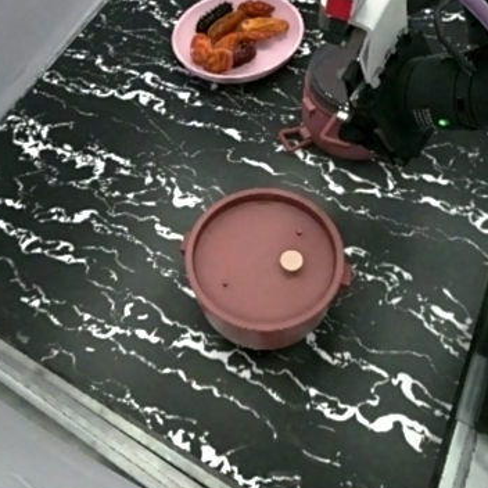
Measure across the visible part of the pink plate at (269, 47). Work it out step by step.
Physical size ≈ 19.8 cm
Opposite edges: (171, 36), (301, 36)
Size in the image = 301 - 171 = 130 px
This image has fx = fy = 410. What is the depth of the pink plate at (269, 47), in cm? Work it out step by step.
Distance from the camera = focal length · physical size / size in the image = 410 · 19.8 / 130 = 62.4 cm
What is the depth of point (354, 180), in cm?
52.0
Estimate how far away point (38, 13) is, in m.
0.681
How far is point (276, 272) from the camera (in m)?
0.385
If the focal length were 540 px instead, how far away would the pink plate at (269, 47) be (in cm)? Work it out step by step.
Distance from the camera = focal length · physical size / size in the image = 540 · 19.8 / 130 = 82.2 cm
